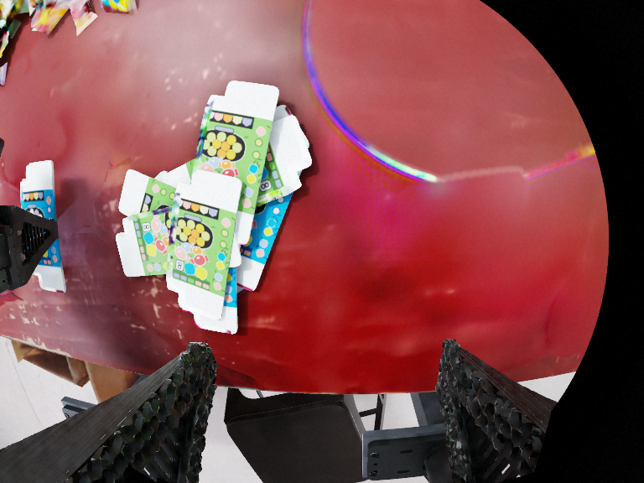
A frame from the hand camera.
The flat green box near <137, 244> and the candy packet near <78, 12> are 274 mm apart.
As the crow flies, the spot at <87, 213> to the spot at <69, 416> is 329 mm.
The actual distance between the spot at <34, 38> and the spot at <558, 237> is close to 645 mm.
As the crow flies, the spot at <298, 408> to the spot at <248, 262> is 478 mm.
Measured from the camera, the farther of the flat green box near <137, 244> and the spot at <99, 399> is the spot at <99, 399>.
